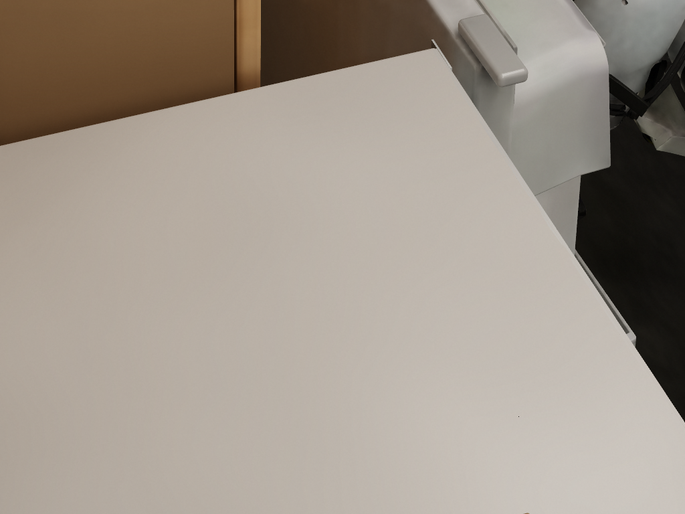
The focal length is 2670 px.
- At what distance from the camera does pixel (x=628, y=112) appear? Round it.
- approx. 7 feet
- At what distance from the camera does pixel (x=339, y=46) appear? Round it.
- approx. 7 feet
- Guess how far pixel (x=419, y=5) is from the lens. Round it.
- approx. 7 feet
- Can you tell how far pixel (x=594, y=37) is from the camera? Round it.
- approx. 7 feet
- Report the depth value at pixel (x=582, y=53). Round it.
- approx. 7 feet
